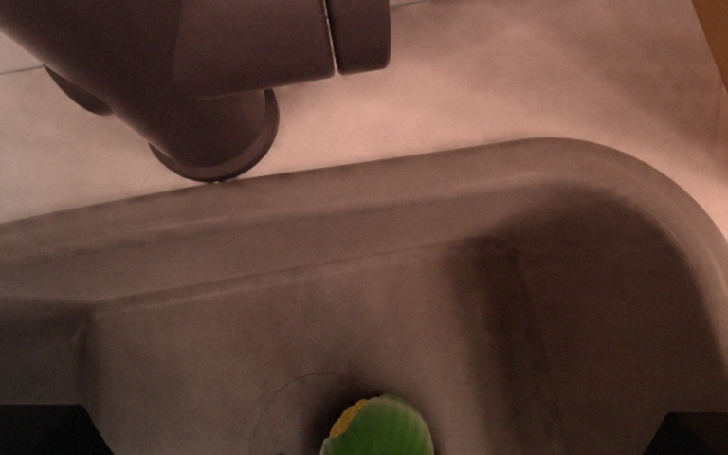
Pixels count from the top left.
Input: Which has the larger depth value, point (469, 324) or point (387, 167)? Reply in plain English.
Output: Of the two, point (469, 324) and point (387, 167), the farther is point (469, 324).
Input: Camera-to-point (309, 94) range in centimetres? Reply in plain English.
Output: Point (309, 94) sits 11.7 cm from the camera.
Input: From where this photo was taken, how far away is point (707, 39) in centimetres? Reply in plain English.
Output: Measured from the camera, point (707, 39) is 11.5 cm away.
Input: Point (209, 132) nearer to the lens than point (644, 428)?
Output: Yes.
